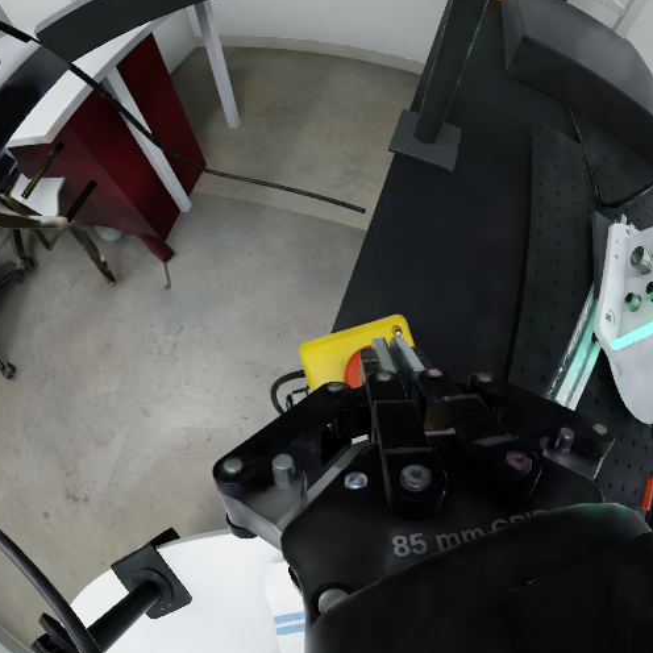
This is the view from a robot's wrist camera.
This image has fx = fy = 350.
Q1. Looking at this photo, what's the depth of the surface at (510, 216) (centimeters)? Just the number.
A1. 32.9

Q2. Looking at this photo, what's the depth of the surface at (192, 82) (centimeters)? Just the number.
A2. 142.5

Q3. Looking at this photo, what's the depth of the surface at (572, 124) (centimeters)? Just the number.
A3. 38.8

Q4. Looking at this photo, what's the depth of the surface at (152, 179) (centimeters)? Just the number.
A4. 95.4

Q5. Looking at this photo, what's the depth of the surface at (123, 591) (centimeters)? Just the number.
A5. 27.9

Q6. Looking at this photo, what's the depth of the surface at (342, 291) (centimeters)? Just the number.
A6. 112.8

